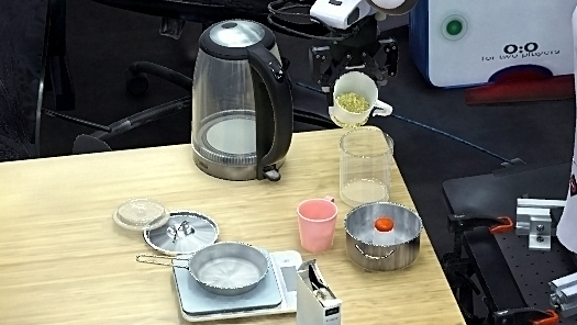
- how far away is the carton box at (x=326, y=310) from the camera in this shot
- 10.7 feet
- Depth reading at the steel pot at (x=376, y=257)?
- 11.7 feet
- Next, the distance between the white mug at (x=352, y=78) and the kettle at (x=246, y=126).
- 0.6 feet
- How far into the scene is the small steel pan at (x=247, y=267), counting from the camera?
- 11.8 feet
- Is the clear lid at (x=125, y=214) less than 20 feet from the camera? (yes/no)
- Yes
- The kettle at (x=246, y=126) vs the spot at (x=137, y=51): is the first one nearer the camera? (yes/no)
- Yes
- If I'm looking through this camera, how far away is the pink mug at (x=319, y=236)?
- 12.0 feet
